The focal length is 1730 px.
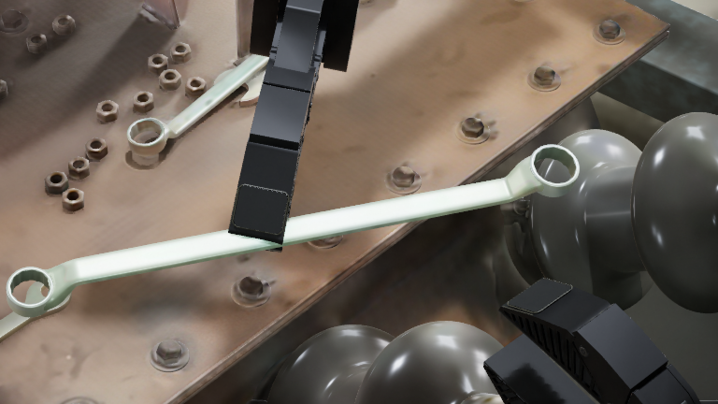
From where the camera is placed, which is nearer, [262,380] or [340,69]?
[340,69]

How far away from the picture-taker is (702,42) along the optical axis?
2124 mm

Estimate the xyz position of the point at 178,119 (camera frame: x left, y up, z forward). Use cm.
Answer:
(12.6, 5.7, 120.5)

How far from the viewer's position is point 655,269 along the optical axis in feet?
3.64

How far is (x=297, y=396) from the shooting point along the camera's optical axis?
1071mm

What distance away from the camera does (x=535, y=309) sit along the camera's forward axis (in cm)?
76.8

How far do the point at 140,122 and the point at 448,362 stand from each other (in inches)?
12.06

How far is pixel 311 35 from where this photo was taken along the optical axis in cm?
88.1

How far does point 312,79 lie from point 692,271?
355 mm

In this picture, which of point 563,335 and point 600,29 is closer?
point 563,335

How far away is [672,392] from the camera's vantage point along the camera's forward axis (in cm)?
74.0

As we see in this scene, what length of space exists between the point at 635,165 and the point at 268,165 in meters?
0.42

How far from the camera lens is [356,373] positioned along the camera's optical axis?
3.554 feet

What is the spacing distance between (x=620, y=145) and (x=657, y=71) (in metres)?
0.89

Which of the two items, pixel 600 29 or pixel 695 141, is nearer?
pixel 695 141

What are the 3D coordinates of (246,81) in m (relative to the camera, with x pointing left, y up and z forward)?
(0.080, 0.086, 1.237)

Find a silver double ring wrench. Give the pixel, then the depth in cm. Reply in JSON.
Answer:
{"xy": [248, 67], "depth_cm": 123.8}

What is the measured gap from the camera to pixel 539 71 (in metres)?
1.25
